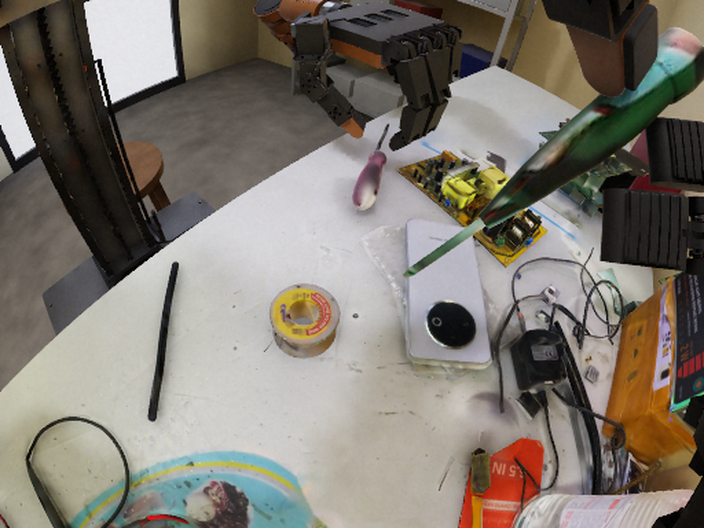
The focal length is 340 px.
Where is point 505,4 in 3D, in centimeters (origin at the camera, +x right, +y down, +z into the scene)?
(70.3, -118.8, 110.7)

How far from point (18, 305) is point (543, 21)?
9.553ft

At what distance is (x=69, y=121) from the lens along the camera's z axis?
0.375 meters

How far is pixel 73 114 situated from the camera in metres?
0.392

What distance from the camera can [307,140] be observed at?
72.18 inches

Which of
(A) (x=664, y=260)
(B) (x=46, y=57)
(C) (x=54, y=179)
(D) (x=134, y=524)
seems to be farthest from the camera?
(C) (x=54, y=179)

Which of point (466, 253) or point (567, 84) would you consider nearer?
point (466, 253)

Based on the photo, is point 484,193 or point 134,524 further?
point 484,193

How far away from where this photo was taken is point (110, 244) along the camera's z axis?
61.2 centimetres

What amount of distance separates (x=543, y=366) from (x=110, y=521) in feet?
1.265

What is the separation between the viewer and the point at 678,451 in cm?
17.5

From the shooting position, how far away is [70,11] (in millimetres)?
273

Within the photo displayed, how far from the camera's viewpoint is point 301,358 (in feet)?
0.894

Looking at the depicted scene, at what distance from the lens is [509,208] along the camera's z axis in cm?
10.0

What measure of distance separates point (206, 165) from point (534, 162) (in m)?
1.781

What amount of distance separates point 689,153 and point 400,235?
31.1 centimetres

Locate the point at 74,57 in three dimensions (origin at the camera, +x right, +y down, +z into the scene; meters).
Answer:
(-0.440, -0.329, 0.332)
